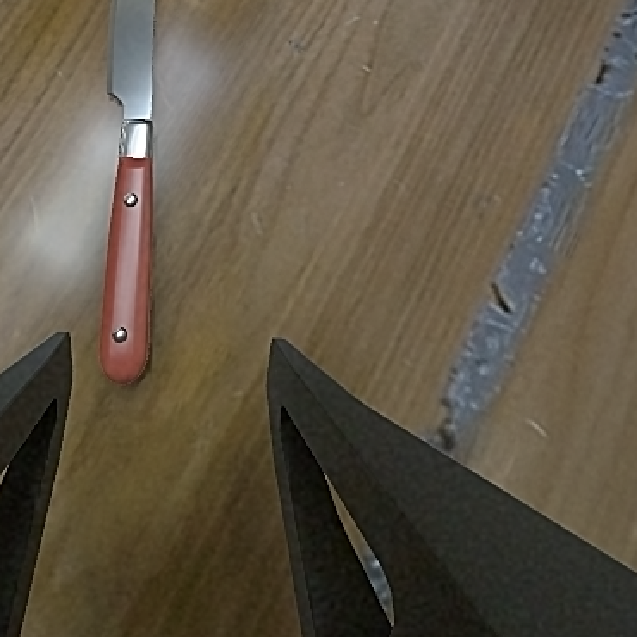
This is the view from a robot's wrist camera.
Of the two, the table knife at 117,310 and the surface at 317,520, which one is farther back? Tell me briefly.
The table knife at 117,310 is further away.
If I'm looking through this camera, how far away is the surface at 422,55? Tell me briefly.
22.0 cm, roughly.
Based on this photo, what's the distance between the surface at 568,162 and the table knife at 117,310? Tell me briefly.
Around 19.9 cm, point to point.
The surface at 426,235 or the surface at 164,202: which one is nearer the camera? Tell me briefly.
The surface at 164,202 sits closer.
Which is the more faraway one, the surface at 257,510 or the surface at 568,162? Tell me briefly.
It would be the surface at 568,162.
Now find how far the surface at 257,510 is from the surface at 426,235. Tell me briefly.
About 12.6 cm apart.
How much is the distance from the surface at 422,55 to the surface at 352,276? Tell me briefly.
approx 10.2 cm
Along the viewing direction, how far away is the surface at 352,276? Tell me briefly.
21.3 cm.
